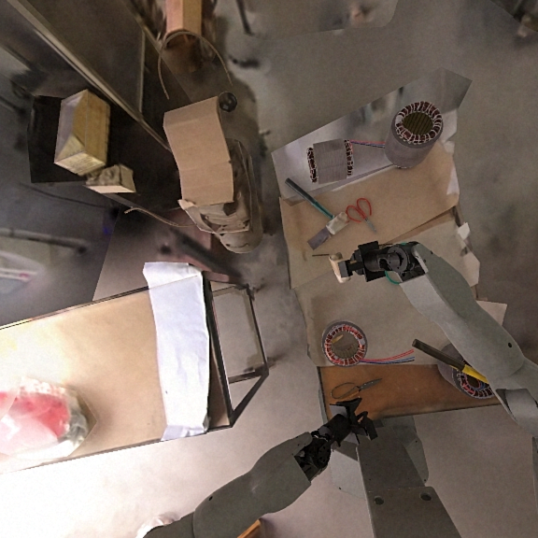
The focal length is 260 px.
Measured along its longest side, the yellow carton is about 343 millimetres.
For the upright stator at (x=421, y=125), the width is 161 millimetres.
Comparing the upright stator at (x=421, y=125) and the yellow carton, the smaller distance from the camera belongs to the upright stator.
